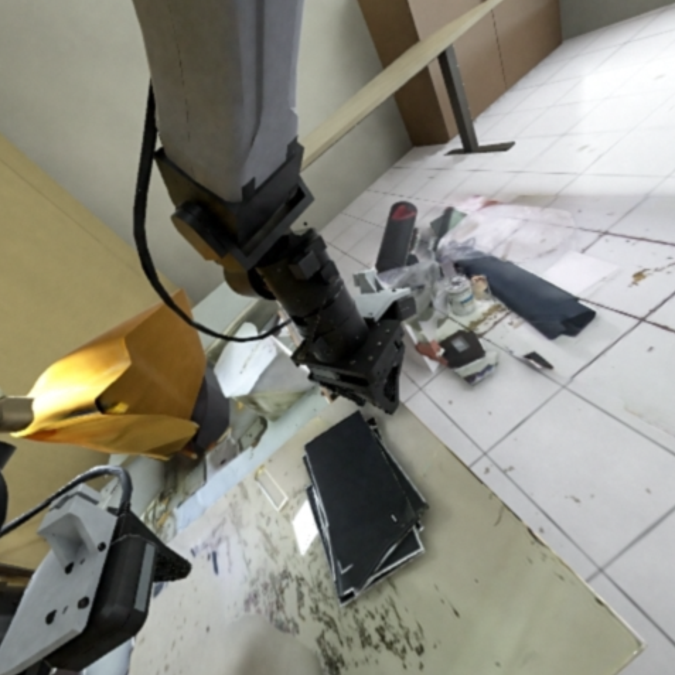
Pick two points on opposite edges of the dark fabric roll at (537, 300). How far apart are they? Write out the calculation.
Real span ≈ 49.9 cm
Opposite edges: (467, 265), (587, 325)
Apparent span = √((587 − 467)² + (325 − 265)²) = 134 px
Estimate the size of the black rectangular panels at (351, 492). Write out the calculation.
Real span ≈ 11.7 cm
Opposite edges: (320, 434), (379, 545)
Apparent span = √((379 − 320)² + (545 − 434)²) = 126 px
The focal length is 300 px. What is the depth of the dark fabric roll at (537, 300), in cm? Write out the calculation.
Depth = focal length × real span / apparent span = 300 × 49.9 / 134 = 111.7 cm
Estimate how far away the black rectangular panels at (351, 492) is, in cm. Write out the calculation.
Depth = focal length × real span / apparent span = 300 × 11.7 / 126 = 27.9 cm
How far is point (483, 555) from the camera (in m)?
0.210
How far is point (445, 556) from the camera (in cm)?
22.1
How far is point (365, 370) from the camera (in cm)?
23.8
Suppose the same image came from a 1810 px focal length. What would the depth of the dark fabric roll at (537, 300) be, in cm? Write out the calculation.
Depth = focal length × real span / apparent span = 1810 × 49.9 / 134 = 674.0 cm
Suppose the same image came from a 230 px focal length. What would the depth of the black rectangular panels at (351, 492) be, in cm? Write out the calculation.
Depth = focal length × real span / apparent span = 230 × 11.7 / 126 = 21.4 cm
